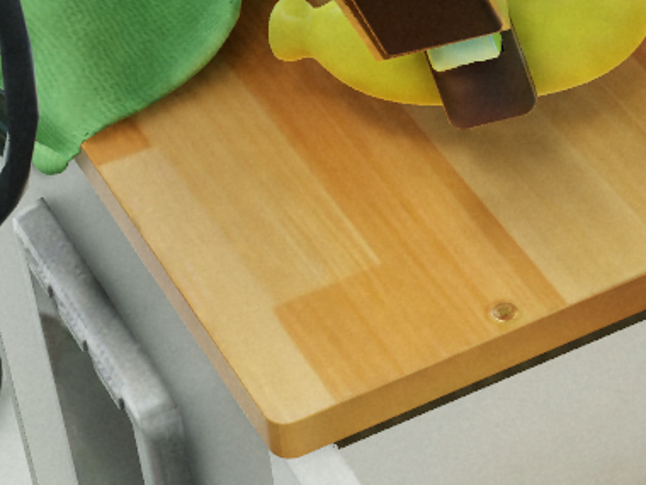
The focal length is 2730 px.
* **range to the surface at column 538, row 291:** 0.641 m.
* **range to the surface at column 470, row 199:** 0.667 m.
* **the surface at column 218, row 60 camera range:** 0.716 m.
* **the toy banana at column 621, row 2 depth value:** 0.666 m.
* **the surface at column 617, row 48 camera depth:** 0.668 m.
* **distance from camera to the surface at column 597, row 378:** 0.654 m.
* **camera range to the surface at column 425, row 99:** 0.667 m.
